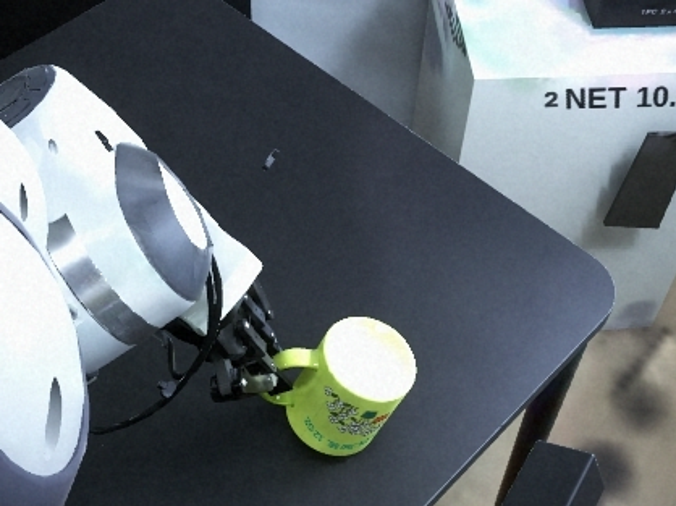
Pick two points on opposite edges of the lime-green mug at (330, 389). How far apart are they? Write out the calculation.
True span: about 12.4 cm
Edge pixels: (292, 428), (392, 328)
Span in the image = sqrt((392 - 292)^2 + (428 - 328)^2) = 141 px
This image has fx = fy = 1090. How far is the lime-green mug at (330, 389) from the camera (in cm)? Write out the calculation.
Distance from the camera = focal length * true span / span in the image = 1090 * 12.4 / 141 = 95.9 cm
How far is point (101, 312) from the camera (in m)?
0.614
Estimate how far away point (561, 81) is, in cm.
147.0
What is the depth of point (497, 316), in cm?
107.5
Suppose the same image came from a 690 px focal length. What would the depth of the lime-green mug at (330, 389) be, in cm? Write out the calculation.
Distance from the camera = focal length * true span / span in the image = 690 * 12.4 / 141 = 60.7 cm
